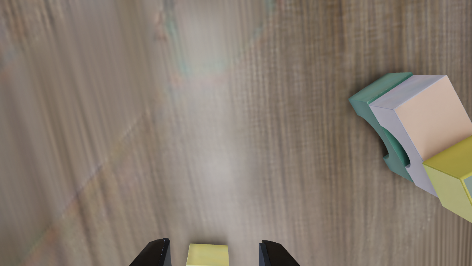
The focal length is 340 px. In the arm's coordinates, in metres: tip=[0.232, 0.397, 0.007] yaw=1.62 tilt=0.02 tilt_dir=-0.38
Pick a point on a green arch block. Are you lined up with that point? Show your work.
Green arch block: at (401, 157)
Spot straight below the gripper: (215, 218)
Error right in the image ≈ 0.114 m
Error up in the image ≈ 0.053 m
Image right, in the arm's axes = (cos(yaw), sin(yaw)) = (cos(1.62), sin(1.62)) = (-0.049, 0.999)
Image up, in the arm's axes = (-sin(yaw), cos(yaw)) = (-0.999, -0.049)
Move = error right * image right + error up * image up = 0.114 * (-0.049, 0.999) + 0.053 * (-0.999, -0.049) = (-0.059, 0.111) m
Goal = tip + move = (0.232, 0.397) + (-0.059, 0.111) = (0.173, 0.508) m
Length of the move = sqrt((-0.059)^2 + 0.111^2) = 0.126 m
Lined up (within 0.02 m)? 0.126 >= 0.02, so no
